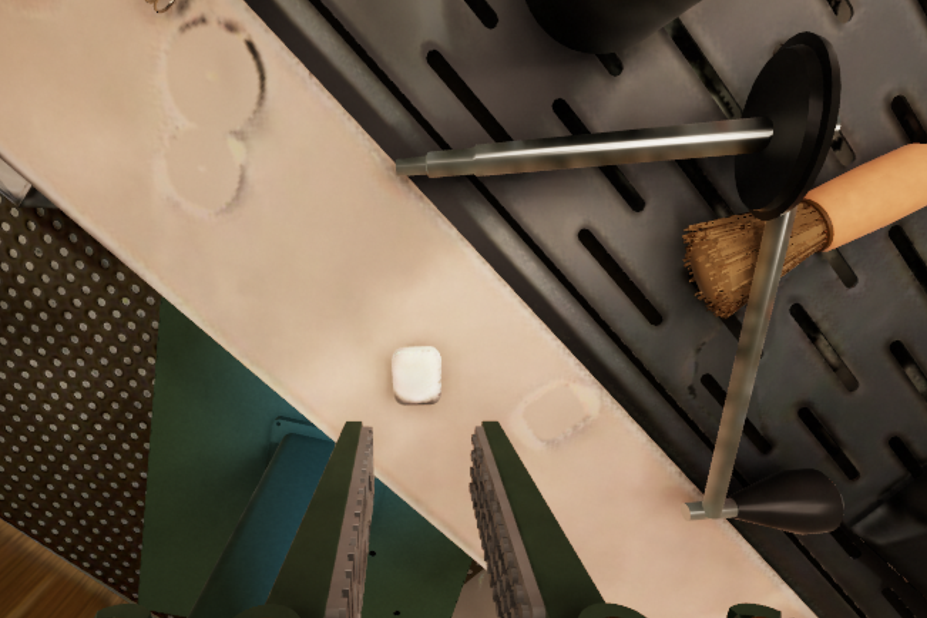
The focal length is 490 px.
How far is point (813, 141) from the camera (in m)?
0.113
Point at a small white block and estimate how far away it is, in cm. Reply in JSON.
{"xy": [413, 365], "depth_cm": 16.5}
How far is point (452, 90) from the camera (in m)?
0.150
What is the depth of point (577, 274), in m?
0.166
